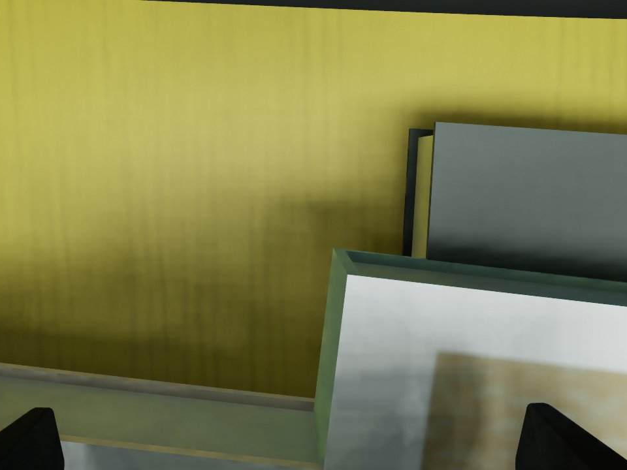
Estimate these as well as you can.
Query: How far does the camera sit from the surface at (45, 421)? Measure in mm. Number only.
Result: 106
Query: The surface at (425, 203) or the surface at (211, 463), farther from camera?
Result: surface at (425, 203)
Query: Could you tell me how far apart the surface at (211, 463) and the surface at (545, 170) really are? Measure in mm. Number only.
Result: 95
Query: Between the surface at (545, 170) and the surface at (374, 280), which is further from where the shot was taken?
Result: surface at (545, 170)
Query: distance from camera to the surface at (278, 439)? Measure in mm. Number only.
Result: 144
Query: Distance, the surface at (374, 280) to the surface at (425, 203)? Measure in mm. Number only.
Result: 58
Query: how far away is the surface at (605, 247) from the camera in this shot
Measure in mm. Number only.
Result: 157
